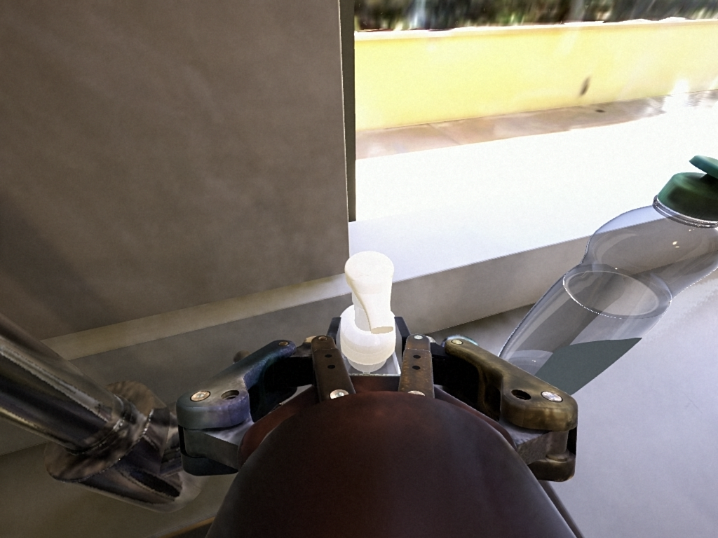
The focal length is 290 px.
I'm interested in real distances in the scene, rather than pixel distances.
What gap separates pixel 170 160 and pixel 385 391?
171 millimetres

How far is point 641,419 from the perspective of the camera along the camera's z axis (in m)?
0.268

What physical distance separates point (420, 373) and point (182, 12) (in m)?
0.179

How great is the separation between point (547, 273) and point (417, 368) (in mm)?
291

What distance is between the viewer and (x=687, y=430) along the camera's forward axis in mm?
261

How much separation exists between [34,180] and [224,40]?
0.394 ft

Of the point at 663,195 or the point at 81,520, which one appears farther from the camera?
the point at 81,520

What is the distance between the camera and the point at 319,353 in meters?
0.122

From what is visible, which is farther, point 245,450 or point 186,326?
point 186,326

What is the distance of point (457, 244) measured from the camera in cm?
29.0

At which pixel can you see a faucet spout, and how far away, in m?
[45, 389], 0.122 m

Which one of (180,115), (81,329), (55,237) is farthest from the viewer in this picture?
(81,329)

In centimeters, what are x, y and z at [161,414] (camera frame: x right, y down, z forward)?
(-12.3, 9.1, 18.0)

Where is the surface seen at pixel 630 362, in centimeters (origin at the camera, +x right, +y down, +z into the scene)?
(29.0, 10.0, 30.9)

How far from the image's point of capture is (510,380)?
0.109 metres

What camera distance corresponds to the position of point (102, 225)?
0.172m

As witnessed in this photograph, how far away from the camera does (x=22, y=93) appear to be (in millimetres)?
125

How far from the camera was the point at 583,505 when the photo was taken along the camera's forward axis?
224 mm
